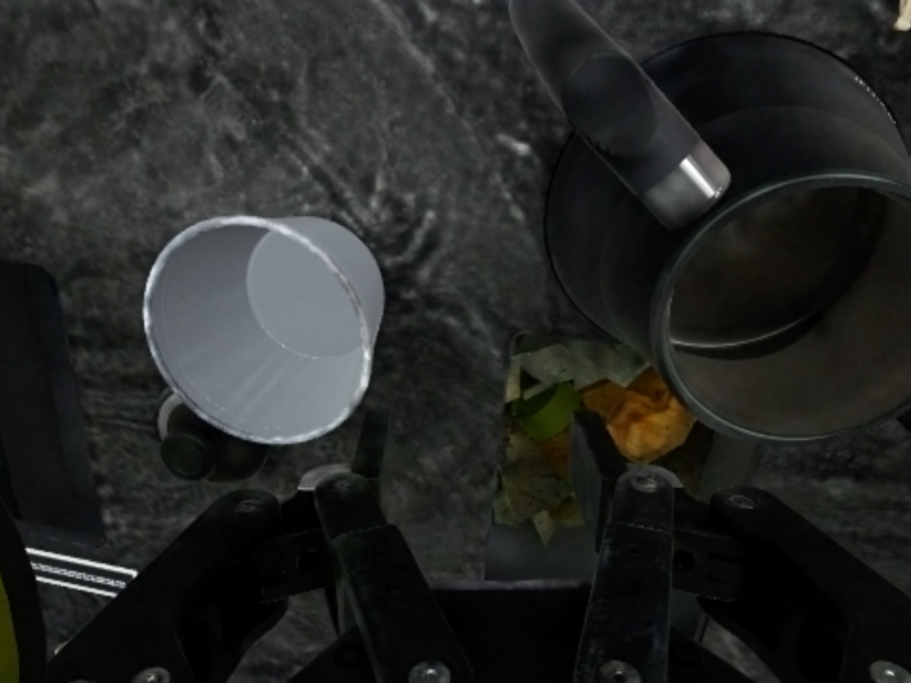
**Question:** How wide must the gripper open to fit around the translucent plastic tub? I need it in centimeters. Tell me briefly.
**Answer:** I'd estimate 11.8 cm.

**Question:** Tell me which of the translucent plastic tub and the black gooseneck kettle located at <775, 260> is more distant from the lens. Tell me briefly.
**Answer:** That's the translucent plastic tub.

